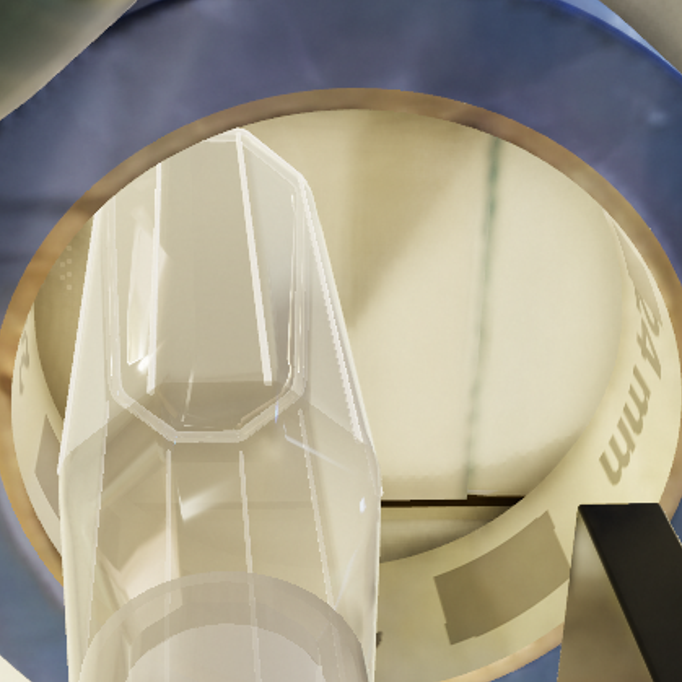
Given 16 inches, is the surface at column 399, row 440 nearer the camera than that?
Yep

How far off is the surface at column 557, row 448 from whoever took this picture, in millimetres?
199 millimetres

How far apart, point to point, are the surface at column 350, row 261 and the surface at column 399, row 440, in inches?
1.1 inches

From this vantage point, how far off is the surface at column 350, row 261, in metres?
0.182 metres

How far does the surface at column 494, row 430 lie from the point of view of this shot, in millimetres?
197 millimetres

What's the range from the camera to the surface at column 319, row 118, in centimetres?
17.3 centimetres

